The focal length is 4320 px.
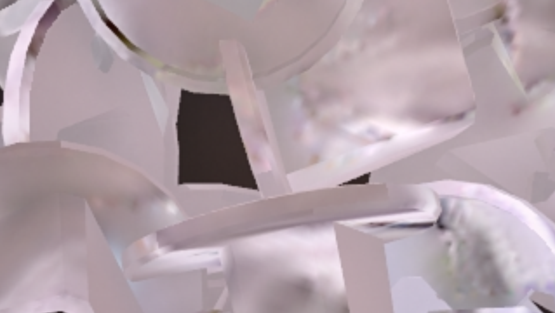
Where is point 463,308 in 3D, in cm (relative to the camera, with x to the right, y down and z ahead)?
(2.0, 1.6, 45.3)

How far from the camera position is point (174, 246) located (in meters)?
0.44

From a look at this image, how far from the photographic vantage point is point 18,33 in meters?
0.48

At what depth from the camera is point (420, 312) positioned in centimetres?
46.8

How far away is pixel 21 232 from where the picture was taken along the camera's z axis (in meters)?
0.44

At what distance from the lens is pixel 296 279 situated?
0.44 metres

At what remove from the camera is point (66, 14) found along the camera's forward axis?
0.47 m

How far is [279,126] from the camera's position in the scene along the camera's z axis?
46.9 cm

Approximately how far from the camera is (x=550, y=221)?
44.9 cm

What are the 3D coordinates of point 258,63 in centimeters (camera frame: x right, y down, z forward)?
(-0.2, -1.0, 46.4)

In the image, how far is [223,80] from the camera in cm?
46.4
